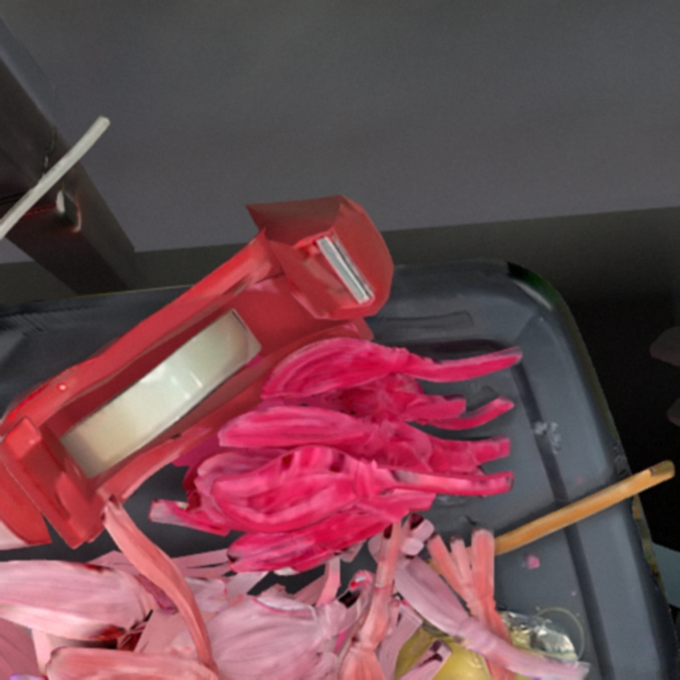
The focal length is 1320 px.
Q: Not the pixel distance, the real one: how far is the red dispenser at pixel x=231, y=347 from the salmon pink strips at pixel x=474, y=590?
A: Approximately 0.178 m.
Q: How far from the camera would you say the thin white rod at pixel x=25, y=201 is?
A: Looks like 0.641 m.
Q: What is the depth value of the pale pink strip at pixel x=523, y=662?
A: 0.627 m, roughly.
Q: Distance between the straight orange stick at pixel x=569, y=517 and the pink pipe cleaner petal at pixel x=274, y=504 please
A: The distance is about 0.176 m.
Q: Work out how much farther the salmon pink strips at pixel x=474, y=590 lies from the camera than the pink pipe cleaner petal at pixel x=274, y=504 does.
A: 0.097 m behind.
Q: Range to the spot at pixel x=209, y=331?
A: I'd say 0.559 m.
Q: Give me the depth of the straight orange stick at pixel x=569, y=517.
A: Somewhere near 0.646 m.
